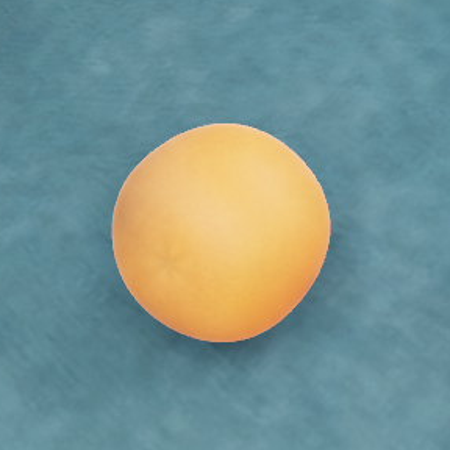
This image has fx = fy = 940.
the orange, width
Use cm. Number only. 7.4
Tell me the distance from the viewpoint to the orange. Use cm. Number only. 31.1
